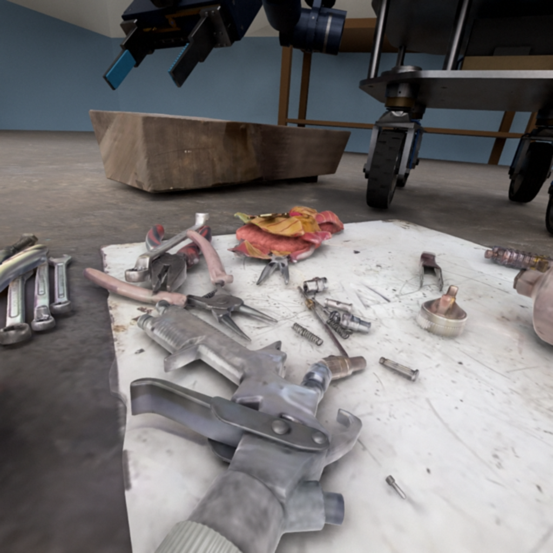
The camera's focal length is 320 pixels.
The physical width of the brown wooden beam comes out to 14.0 cm.
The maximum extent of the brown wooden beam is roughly 66.3 cm.
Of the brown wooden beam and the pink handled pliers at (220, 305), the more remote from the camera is the brown wooden beam.
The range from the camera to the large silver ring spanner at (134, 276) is 27.7 cm.
